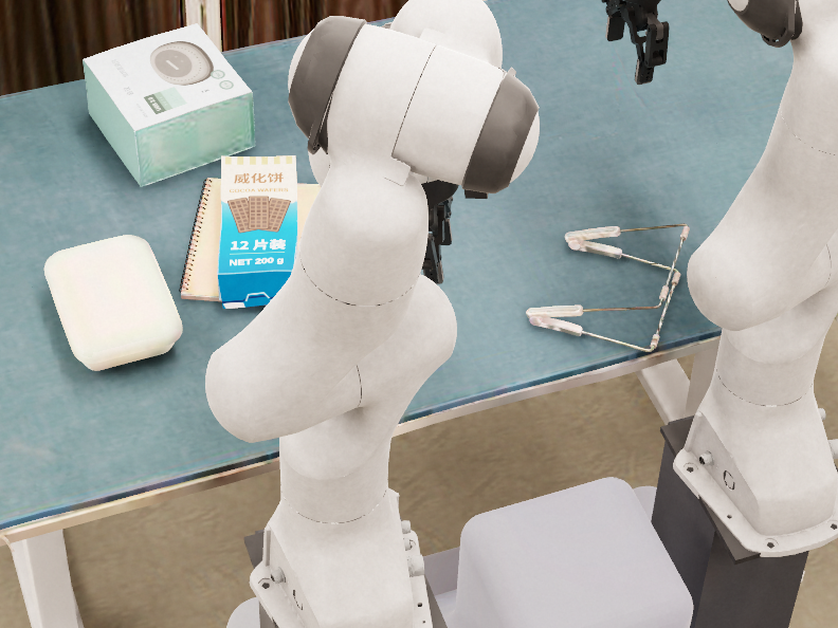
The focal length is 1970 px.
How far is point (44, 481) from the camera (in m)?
2.19
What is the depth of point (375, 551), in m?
2.03
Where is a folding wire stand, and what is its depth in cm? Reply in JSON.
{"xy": [543, 318], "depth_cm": 241.0}
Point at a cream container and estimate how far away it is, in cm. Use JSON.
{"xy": [122, 278], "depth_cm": 234.5}
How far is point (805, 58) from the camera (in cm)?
185.9
